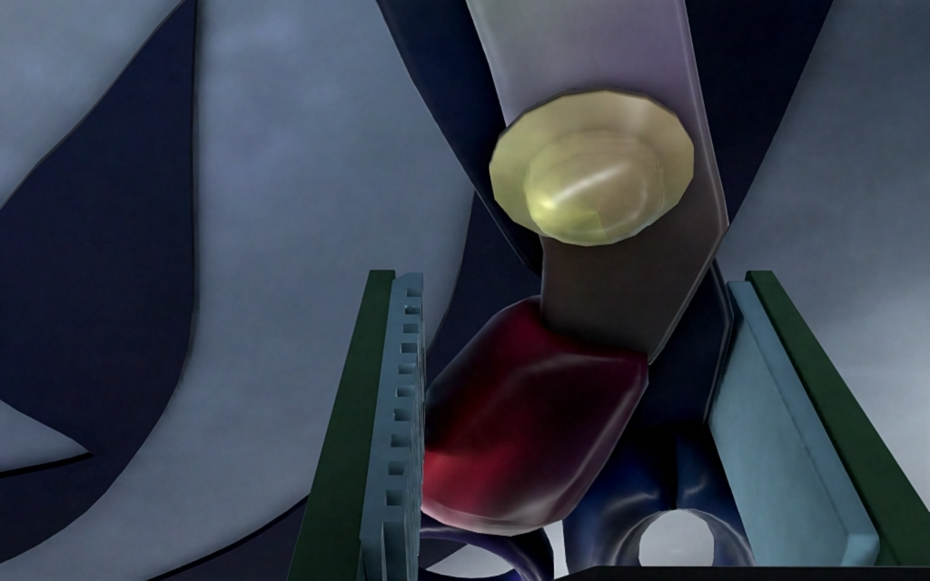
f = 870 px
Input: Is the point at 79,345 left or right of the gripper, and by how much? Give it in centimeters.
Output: Something like 13.1 centimetres left.
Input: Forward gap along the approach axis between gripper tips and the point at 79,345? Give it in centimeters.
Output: 11.0 centimetres more.
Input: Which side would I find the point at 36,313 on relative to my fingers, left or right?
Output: Going by the photo, left.
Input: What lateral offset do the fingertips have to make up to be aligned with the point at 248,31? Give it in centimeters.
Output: Just about 6.1 centimetres left.
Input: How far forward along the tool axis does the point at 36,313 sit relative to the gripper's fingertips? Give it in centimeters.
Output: Approximately 10.6 centimetres.
